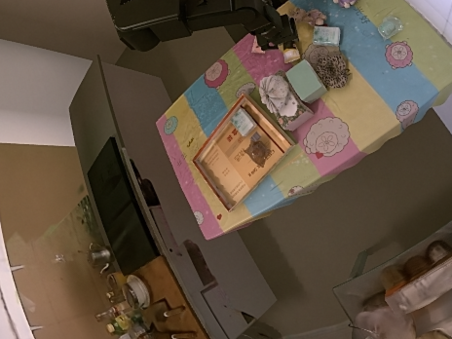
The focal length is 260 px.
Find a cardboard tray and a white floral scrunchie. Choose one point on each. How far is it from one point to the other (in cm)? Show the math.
Cardboard tray: pixel (222, 162), depth ≈ 88.5 cm
White floral scrunchie: pixel (275, 87), depth ≈ 71.2 cm
Difference in the image plane ≈ 27.3 cm
Depth difference = 88.5 - 71.2 = 17.3 cm
Straight-line distance = √(difference in the image plane² + depth difference²) = √(27.3² + 17.3²) = 32.3 cm
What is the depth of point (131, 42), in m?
0.546
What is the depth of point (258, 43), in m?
0.683
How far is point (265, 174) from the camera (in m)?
0.765
